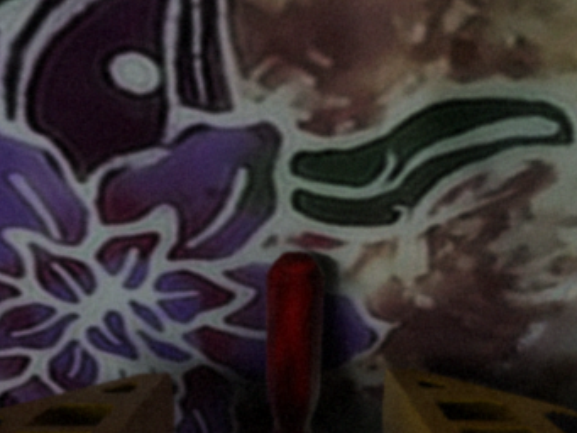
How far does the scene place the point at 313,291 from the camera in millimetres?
120

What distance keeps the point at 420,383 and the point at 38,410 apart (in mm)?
67

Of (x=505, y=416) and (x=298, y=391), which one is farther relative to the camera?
(x=298, y=391)

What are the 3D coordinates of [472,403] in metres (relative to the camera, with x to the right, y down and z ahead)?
(0.031, 0.031, 0.112)

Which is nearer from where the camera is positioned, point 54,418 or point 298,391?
point 54,418

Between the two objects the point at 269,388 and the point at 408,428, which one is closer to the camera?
the point at 408,428

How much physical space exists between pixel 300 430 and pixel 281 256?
43 mm

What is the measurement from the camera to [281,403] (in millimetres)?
136

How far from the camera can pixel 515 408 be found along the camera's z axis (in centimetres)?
10.7

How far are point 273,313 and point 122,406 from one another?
3.1 centimetres

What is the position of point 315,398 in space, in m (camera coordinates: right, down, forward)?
(0.006, 0.038, 0.140)

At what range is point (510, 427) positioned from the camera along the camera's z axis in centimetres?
9.9

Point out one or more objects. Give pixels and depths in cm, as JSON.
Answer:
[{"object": "red handled screwdriver", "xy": [286, 335], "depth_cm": 12.5}]

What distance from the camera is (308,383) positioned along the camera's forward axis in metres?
0.133

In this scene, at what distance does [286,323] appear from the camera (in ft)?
0.405

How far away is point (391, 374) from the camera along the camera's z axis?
12.7cm

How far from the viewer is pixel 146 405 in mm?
115

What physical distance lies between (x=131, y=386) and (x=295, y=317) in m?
0.033
